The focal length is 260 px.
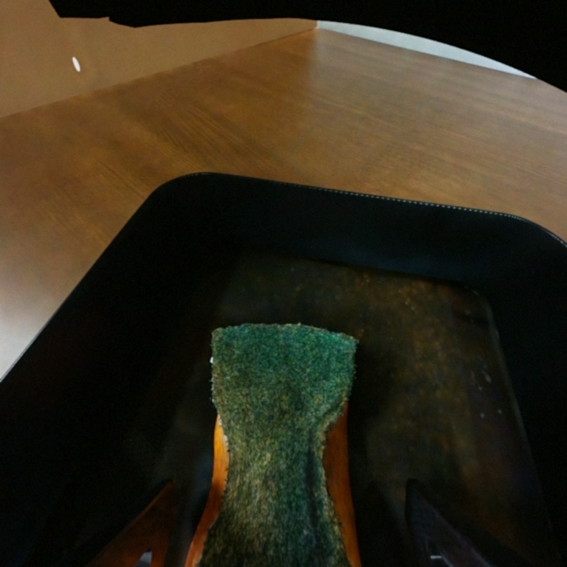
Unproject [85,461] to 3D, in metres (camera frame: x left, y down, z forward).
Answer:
(0.073, 0.066, 0.096)

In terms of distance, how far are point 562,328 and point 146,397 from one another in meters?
0.169

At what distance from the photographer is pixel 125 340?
112mm

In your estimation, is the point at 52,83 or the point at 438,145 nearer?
the point at 438,145

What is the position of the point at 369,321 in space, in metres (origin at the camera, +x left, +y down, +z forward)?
(-0.043, 0.019, 0.130)

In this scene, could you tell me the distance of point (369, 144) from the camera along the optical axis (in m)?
0.237

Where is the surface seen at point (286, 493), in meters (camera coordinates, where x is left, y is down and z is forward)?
(-0.001, 0.060, 0.074)

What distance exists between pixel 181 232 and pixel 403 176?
17.7 centimetres

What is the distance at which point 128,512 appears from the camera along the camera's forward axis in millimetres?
63

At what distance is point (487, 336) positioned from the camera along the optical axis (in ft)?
0.414

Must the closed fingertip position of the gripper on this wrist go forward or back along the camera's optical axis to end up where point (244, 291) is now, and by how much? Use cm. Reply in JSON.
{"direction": "forward", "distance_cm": 5.8}

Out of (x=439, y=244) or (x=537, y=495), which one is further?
(x=439, y=244)

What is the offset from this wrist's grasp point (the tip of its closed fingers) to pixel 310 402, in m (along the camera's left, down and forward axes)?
(-0.007, -0.029, 0.005)

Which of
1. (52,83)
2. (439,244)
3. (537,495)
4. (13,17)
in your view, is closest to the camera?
(537,495)

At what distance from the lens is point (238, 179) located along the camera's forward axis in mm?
131

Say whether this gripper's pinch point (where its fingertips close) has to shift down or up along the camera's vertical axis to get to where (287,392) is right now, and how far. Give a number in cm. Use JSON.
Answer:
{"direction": "up", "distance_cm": 3.2}

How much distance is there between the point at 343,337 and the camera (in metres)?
0.095

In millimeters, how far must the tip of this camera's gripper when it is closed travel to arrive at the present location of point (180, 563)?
40

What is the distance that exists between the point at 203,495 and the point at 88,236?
16.2 centimetres

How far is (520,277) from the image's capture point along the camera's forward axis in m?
0.123

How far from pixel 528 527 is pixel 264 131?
0.972ft

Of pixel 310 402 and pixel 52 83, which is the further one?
pixel 52 83

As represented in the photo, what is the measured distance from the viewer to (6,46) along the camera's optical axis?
23.8 centimetres

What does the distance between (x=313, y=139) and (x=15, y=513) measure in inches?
11.08

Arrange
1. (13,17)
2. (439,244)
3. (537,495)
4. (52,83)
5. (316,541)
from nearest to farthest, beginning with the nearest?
(316,541) → (537,495) → (439,244) → (13,17) → (52,83)

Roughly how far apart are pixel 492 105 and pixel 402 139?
5.68 inches

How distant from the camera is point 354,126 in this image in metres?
0.257
